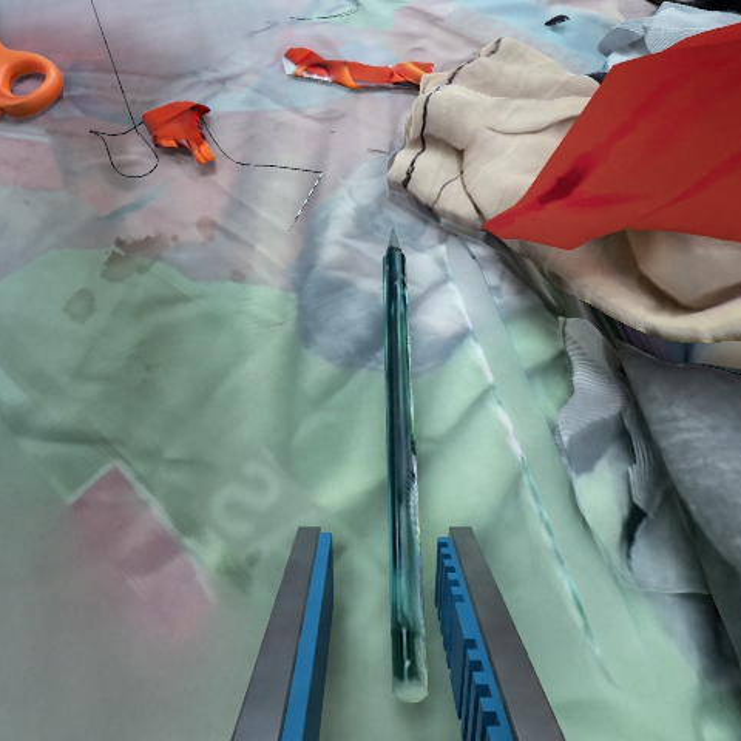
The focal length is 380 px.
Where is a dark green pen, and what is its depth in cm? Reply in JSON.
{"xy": [405, 514], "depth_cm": 10.4}
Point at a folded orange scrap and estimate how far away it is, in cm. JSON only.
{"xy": [380, 77], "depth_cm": 19.4}
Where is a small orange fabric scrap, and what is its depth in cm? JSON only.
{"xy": [175, 124], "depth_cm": 17.6}
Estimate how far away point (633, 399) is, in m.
0.119
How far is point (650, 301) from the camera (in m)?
0.110
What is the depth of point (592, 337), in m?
0.123
